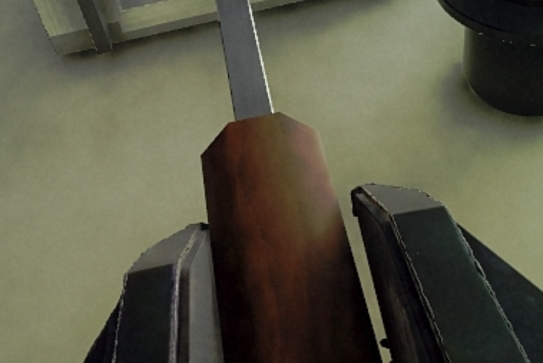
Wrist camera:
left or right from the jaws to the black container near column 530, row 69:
Right.
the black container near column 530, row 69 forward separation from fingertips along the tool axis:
6.3 centimeters.
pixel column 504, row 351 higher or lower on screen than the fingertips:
Lower.
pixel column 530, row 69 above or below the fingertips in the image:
Above.
